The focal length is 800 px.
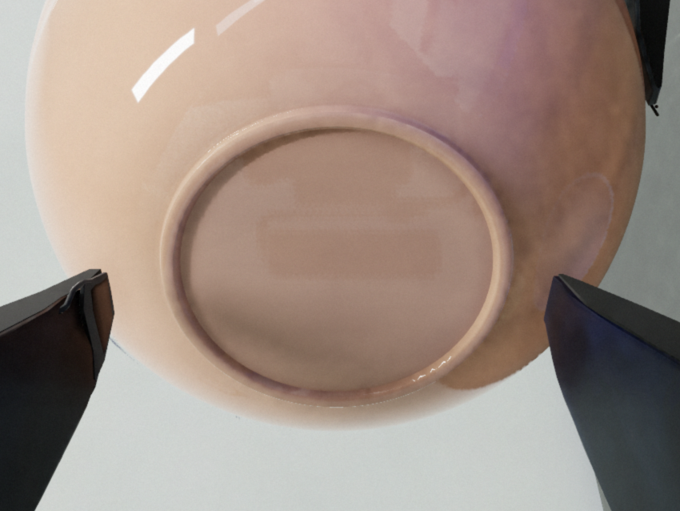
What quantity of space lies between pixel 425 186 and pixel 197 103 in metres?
0.040

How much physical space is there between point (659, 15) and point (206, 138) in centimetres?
11.5

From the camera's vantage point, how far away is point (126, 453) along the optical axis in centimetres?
72.7

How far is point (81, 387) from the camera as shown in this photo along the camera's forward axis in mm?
123

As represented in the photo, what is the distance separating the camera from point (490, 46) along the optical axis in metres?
0.131

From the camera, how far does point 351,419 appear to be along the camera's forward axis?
0.169 metres

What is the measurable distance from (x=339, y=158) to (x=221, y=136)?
0.065ft

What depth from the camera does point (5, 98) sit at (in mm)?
1018

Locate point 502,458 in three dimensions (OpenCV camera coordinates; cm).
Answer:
(15.0, 18.8, 74.1)

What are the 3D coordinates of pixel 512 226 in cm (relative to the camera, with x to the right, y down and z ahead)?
(3.0, -0.5, 14.0)

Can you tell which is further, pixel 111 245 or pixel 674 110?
pixel 674 110

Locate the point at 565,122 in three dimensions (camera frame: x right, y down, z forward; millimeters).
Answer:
(39, -23, 139)

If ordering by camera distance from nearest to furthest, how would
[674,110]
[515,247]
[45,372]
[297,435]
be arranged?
1. [45,372]
2. [515,247]
3. [674,110]
4. [297,435]

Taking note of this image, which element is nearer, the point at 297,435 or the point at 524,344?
the point at 524,344

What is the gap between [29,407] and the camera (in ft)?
0.355

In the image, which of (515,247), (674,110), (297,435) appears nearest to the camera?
(515,247)

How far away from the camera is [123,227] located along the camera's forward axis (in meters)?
0.143

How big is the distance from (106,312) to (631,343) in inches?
3.24

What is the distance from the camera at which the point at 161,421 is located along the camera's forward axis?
29.47 inches

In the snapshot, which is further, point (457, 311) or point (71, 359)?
point (457, 311)

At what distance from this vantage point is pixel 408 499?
0.713m

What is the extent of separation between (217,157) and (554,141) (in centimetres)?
5.8

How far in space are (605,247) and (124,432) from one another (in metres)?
0.654
